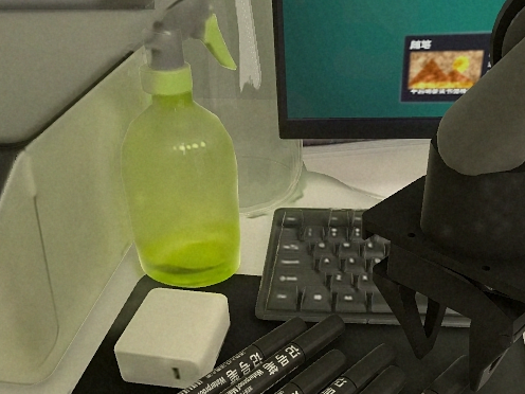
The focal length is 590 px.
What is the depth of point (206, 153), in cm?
39.2
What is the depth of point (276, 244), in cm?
46.6
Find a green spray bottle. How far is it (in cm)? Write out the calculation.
Position in the image: (188, 227)
Opposite edges: (168, 95), (194, 288)
Apparent size = √((194 − 168)² + (288 − 95)²) = 195 px
Physical size ≈ 13.8 cm
Depth = focal length × physical size / apparent size = 590 × 13.8 / 195 = 41.8 cm
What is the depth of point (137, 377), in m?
0.367
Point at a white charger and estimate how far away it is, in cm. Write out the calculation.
Position in the image: (152, 352)
Opposite edges: (123, 332), (223, 343)
Apparent size = √((223 − 123)² + (343 − 332)²) = 101 px
Physical size ≈ 6.5 cm
Depth = focal length × physical size / apparent size = 590 × 6.5 / 101 = 38.0 cm
